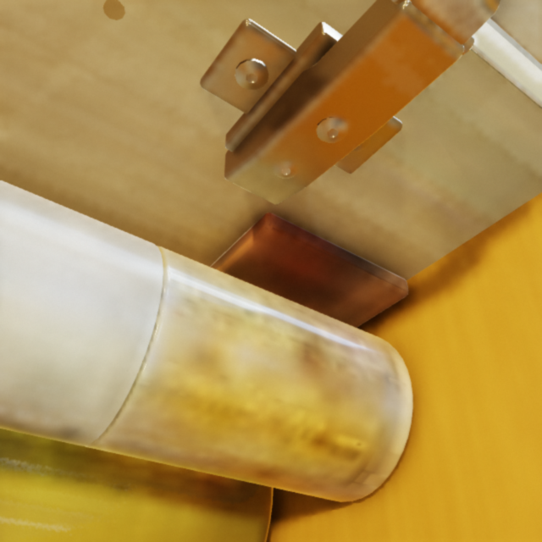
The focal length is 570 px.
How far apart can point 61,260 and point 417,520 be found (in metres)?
0.121

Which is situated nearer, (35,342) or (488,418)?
(35,342)

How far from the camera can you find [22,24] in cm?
12.7

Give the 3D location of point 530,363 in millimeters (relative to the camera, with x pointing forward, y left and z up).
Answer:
(152, -69, -25)

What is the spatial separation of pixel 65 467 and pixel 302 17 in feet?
0.470

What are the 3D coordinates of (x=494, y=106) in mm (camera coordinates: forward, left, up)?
(145, -57, 42)

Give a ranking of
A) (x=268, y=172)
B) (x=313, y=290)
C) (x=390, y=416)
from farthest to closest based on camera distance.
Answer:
(x=313, y=290) > (x=390, y=416) > (x=268, y=172)

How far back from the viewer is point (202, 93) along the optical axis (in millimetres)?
141

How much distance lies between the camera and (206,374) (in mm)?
141

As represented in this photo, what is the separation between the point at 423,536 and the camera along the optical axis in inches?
6.29

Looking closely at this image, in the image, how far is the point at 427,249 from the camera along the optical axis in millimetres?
190

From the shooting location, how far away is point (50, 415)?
0.130 meters

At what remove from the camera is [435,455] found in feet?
0.546

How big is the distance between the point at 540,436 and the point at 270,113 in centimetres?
10.4

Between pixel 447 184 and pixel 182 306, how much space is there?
0.277ft

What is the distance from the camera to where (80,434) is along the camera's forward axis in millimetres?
137

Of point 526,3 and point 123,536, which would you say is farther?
point 123,536
